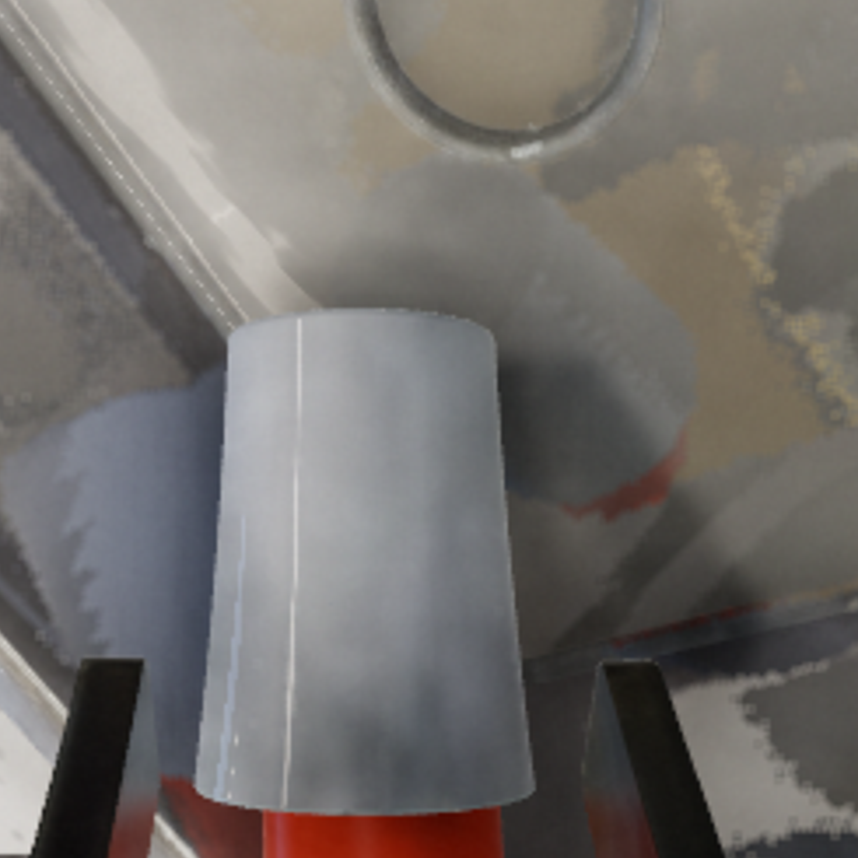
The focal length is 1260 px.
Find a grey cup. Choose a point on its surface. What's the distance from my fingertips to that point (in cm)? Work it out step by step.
Where the fingertips would meet: at (370, 683), depth ≈ 14.7 cm
Grey cup: at (358, 621), depth ≈ 16.1 cm
Ahead = object depth - fingertip depth = 16.1 - 14.7 = 1.4 cm
Right of the fingertips ≈ -0.1 cm
Down from the fingertips ≈ -0.6 cm
Total distance = √(ahead² + right² + down²) = √(1.4² + (-0.1)² + (-0.6)²) = 1.5 cm
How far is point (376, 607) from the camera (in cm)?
16.1
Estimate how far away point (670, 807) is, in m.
0.12
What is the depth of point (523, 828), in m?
0.20
